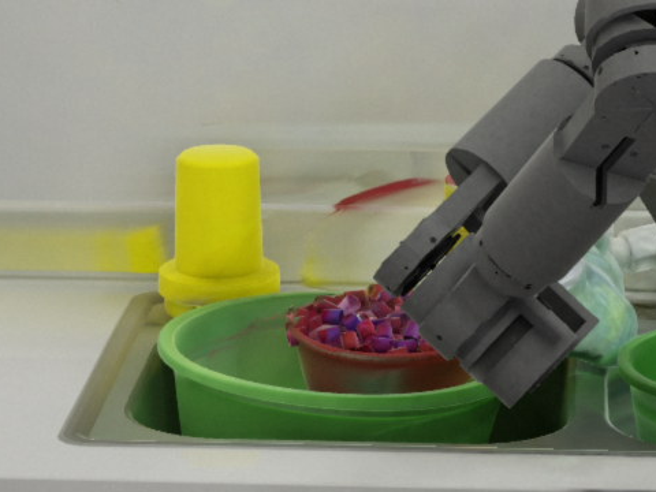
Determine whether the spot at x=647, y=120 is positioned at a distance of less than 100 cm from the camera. No
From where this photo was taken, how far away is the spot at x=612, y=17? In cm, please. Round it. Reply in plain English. It's about 232 cm away.
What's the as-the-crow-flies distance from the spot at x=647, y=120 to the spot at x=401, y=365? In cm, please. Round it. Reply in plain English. My estimate is 68 cm.
